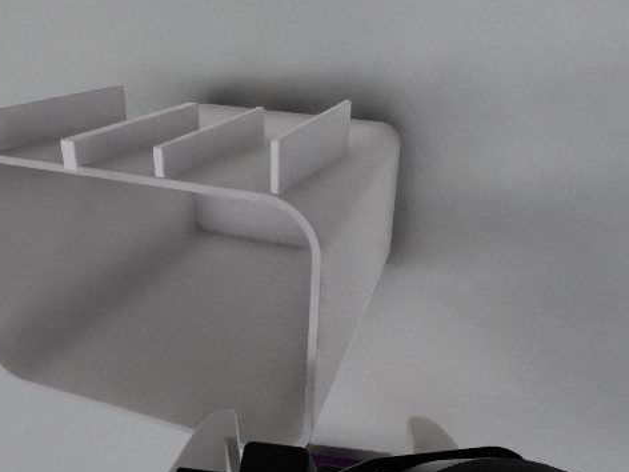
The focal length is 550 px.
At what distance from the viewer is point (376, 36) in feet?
0.597

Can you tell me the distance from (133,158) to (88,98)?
0.038 meters

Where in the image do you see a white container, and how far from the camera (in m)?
[136,268], 0.195 m

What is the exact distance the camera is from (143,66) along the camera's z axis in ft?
0.706

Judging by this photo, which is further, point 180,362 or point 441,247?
point 441,247

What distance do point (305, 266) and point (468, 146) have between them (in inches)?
2.83

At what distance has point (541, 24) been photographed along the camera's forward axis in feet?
0.540

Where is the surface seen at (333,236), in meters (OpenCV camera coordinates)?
(0.004, 0.000, 0.110)

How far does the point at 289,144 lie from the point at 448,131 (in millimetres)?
98

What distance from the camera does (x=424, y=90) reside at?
0.183 metres

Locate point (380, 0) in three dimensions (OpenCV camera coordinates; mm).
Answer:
(21, -76, 177)

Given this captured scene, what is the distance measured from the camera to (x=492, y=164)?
184mm

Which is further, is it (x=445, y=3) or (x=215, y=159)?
(x=445, y=3)

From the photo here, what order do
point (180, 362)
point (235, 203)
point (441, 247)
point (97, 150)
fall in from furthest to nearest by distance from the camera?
point (235, 203) > point (441, 247) > point (180, 362) > point (97, 150)

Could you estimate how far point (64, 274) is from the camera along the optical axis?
0.545 feet

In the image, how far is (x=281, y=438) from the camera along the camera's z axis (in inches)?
5.04

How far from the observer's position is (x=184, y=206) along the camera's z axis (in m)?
0.219

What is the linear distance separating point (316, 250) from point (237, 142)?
0.047 m
